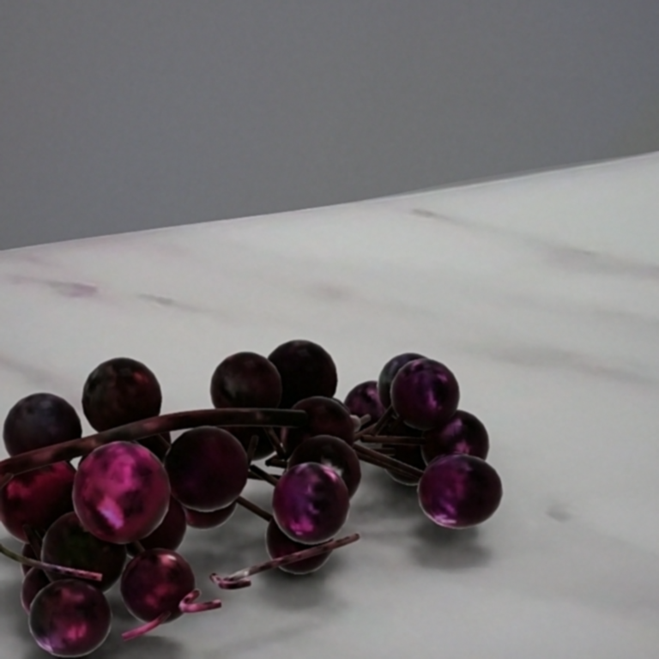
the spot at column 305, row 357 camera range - 0.61 m.
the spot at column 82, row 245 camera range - 0.81 m.
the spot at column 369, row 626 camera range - 0.56 m.
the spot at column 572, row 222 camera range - 0.84 m.
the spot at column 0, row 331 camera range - 0.73 m.
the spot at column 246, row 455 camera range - 0.57 m.
